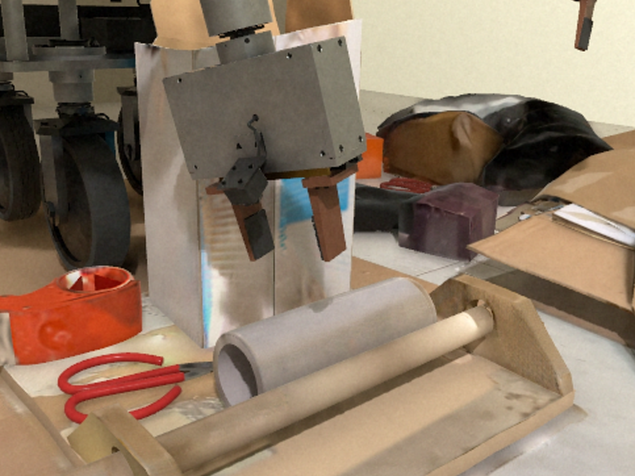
What distance separates the brown rod at (232, 429) from the camera? Give it in inches. No need to be exact. Digits only.
19
Which of the orange curved casing at (41, 326) or the spot at (456, 467) is the shorter distance from the camera?
spot at (456, 467)
Kindly provide the distance between the orange curved casing at (41, 326) and the brown rod at (232, 429). Give it in inches. No need to be exact. Digits only.
10
How do the dark purple box at (456, 217) and the red handled scissors at (111, 387) compare, which is closer to the camera?
red handled scissors
